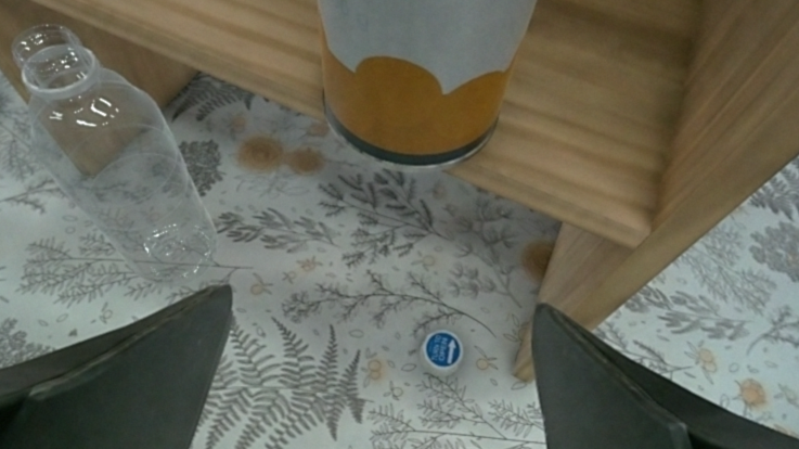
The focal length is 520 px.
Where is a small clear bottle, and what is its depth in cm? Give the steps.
Position in the image: (68, 120)
Endpoints: (64, 192), (161, 113)
Apparent size = √((161 − 64)² + (192 − 113)²) = 125 px
Physical size ≈ 6.5 cm
Distance = focal length × physical size ÷ apparent size = 520 × 6.5 ÷ 125 = 27.0 cm
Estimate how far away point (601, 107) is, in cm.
23.2
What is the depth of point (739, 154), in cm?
15.5
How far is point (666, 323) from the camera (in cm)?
41.3
